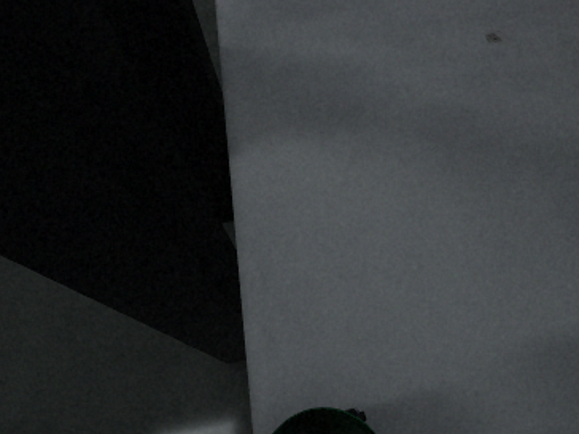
### From the camera's viewpoint, is the spot at (248, 89) closer in than the spot at (406, 199)?
no

### From the camera's viewpoint, is the spot at (124, 239) closer in than the spot at (112, 120)?
no

### From the camera's viewpoint, is the spot at (67, 333) closer in than the spot at (136, 275)?
no

### What is the depth value of the spot at (339, 0), in centimeters?
36.9

